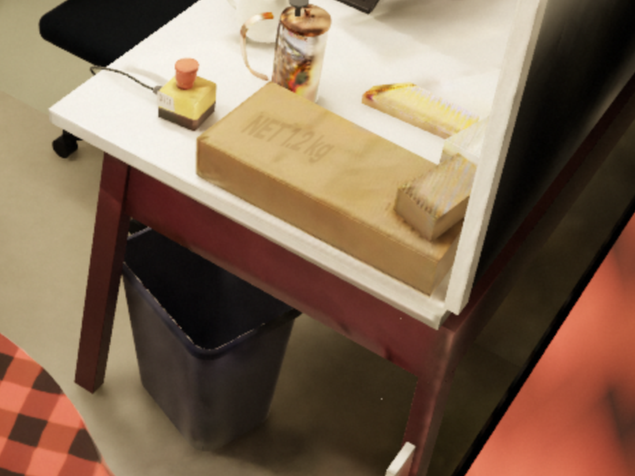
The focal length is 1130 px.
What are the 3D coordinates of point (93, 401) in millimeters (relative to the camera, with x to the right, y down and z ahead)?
(-472, 346, 2408)

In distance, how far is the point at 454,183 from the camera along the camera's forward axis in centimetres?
168.9

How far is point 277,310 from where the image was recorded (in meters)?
2.235

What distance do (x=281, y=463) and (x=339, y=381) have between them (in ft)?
0.814

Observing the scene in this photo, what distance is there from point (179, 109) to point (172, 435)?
2.584ft

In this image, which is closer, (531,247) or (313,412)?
(531,247)

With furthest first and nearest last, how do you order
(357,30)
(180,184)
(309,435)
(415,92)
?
(309,435) > (357,30) > (415,92) > (180,184)

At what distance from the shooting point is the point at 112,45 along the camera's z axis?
2.506 metres

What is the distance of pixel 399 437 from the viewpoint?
2.412m

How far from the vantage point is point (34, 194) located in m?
2.822

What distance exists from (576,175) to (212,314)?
2.870ft

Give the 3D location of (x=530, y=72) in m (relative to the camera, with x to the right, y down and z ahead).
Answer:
(0.266, -0.206, 1.405)

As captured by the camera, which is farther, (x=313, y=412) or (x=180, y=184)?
(x=313, y=412)

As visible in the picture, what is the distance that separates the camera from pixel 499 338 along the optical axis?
2626 millimetres

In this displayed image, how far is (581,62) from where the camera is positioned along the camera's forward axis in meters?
1.644

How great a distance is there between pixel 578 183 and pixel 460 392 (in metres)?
0.648

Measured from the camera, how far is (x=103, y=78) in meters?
1.985
